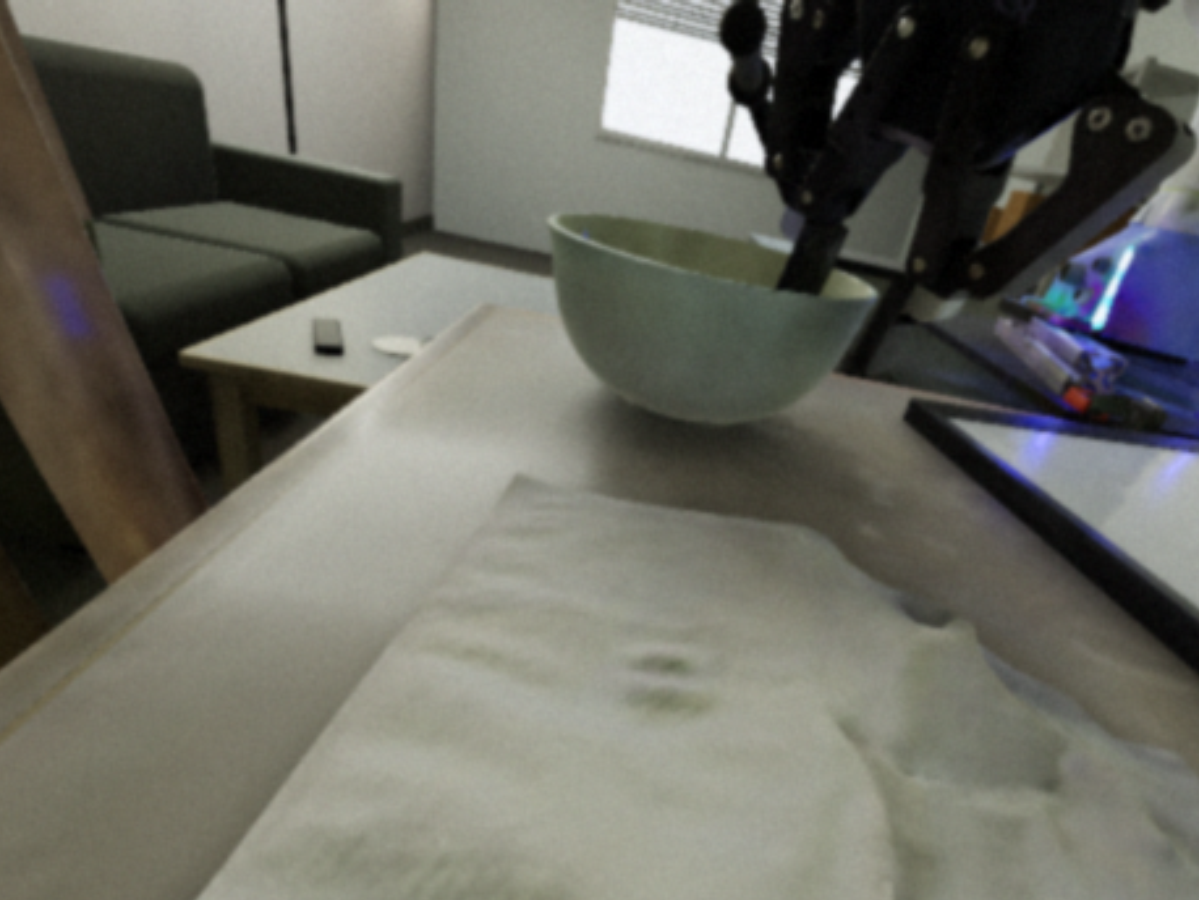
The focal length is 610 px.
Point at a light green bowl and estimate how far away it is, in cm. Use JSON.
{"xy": [616, 296], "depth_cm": 22.8}
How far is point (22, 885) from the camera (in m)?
0.087
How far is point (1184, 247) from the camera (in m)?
0.572
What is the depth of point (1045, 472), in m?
0.299
